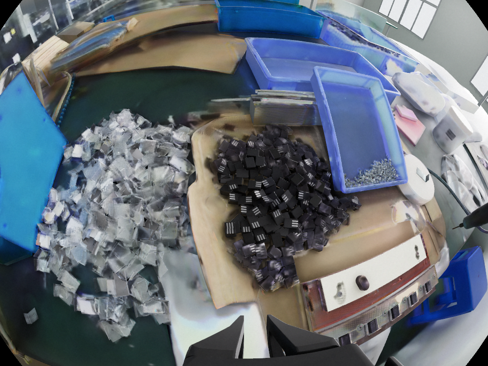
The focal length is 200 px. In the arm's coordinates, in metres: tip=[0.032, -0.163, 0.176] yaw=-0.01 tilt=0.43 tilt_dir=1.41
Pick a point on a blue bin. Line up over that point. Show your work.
Blue bin: at (351, 104)
Going straight down, the gripper lands at: (246, 308)
Offset right in the picture ≈ 0.195 m
Offset up in the picture ≈ 0.309 m
Picture right, in the arm's axes = (cos(yaw), sin(yaw)) = (cos(-0.01), sin(-0.01)) = (1.000, -0.010)
Picture up, in the arm's axes = (-sin(yaw), cos(yaw)) = (0.010, 1.000)
Move = offset right · picture right + offset up · picture up = 0.195 · (1.000, -0.010) + 0.309 · (0.010, 1.000) = (0.198, 0.307) m
Goal = tip + move = (0.032, -0.163) + (0.198, 0.307) = (0.230, 0.144) m
Distance to move = √(0.198² + 0.307²) = 0.365 m
Lined up to begin with (within 0.02 m)? 0.365 ≥ 0.02, so no
